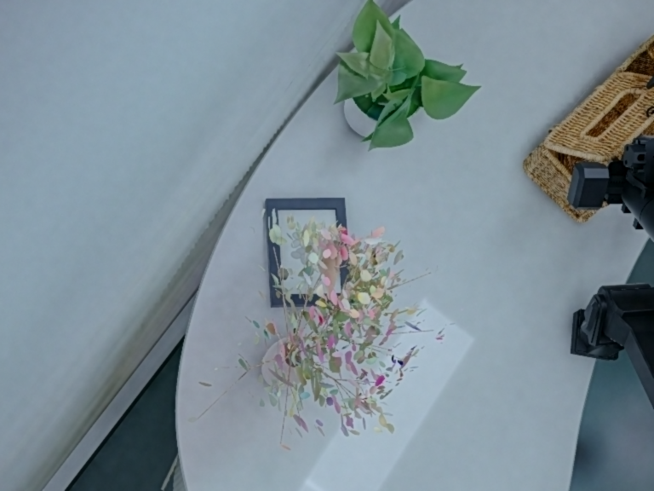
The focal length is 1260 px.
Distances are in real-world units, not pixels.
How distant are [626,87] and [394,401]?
22.05 inches

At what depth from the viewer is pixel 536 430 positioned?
177.2 centimetres

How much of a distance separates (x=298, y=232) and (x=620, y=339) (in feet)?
1.565

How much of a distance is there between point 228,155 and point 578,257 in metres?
0.612

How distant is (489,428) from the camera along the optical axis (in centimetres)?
176.0

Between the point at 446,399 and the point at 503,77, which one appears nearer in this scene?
the point at 446,399

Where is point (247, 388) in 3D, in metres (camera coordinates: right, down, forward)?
(-0.108, 0.194, 1.711)

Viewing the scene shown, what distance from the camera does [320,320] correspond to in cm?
145.9

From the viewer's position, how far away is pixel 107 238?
3.656ft

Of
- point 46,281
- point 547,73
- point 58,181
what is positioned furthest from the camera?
point 547,73

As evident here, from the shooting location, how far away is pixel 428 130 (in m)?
1.867

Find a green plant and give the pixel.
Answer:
(383, 72)

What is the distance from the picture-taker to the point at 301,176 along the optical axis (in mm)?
1810

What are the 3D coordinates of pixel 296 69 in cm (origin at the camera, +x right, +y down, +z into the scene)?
(-3.8, -21.9, 156.6)

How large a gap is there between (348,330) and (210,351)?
322 millimetres

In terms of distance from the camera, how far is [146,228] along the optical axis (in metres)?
1.296

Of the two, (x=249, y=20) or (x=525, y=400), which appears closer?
(x=249, y=20)

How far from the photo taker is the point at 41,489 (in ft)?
7.343
